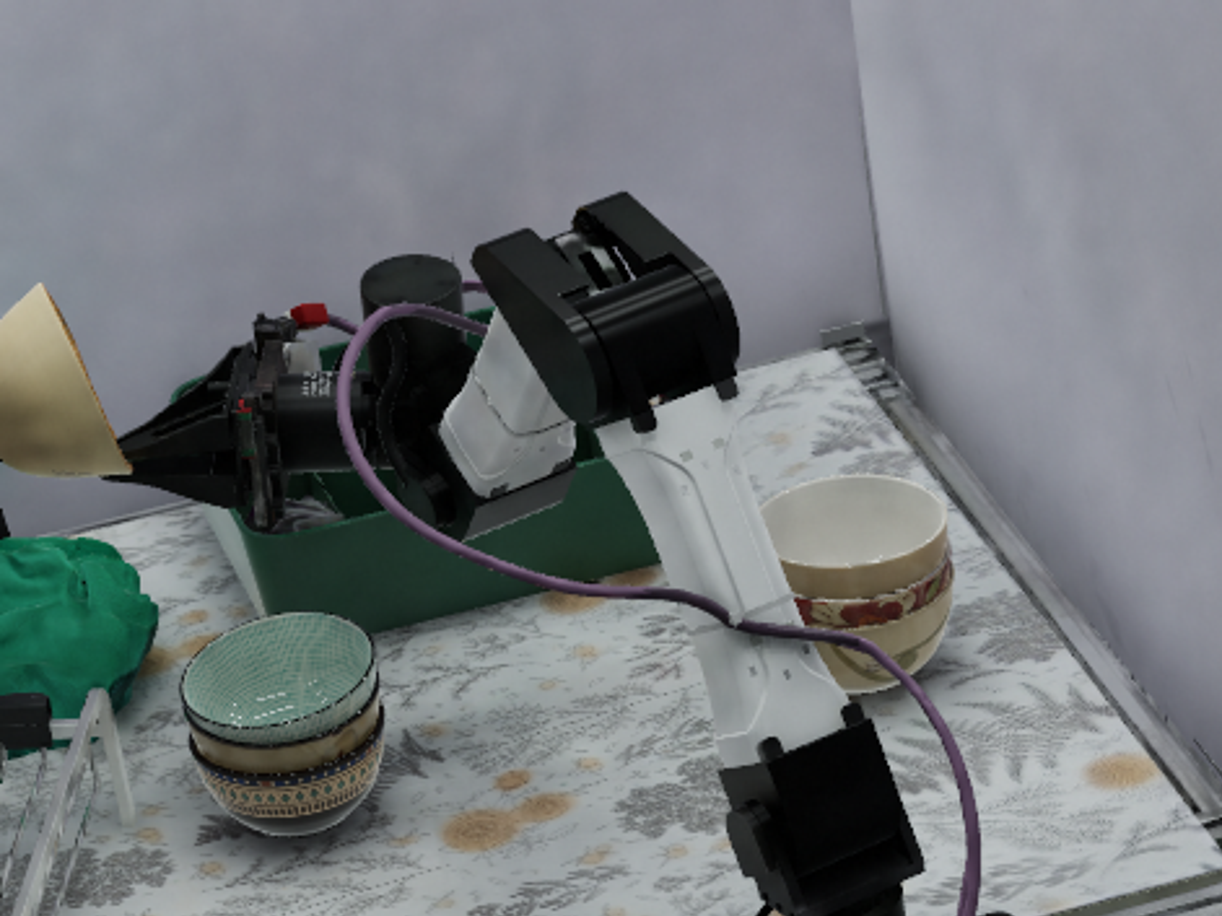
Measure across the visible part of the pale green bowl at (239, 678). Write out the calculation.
Actual span ≈ 11.6 cm
Opposite edges: (179, 689), (375, 667)
Span in the image = √((375 - 179)² + (689 - 667)²) = 197 px
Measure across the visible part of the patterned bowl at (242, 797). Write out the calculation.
Actual span ≈ 9.8 cm
Opposite edges: (210, 791), (380, 761)
Span in the image = √((380 - 210)² + (791 - 761)²) = 173 px
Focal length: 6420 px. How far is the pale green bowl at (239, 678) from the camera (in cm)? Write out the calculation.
Depth = focal length · actual span / span in the image = 6420 · 11.6 / 197 = 378.0 cm
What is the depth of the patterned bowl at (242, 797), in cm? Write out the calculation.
Depth = focal length · actual span / span in the image = 6420 · 9.8 / 173 = 363.7 cm
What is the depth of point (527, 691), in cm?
379.7
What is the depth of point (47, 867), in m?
3.587
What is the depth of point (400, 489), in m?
3.625
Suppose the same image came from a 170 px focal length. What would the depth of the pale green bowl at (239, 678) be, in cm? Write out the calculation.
Depth = focal length · actual span / span in the image = 170 · 11.6 / 197 = 10.0 cm
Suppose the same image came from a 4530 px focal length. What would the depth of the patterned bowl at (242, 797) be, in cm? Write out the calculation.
Depth = focal length · actual span / span in the image = 4530 · 9.8 / 173 = 256.6 cm
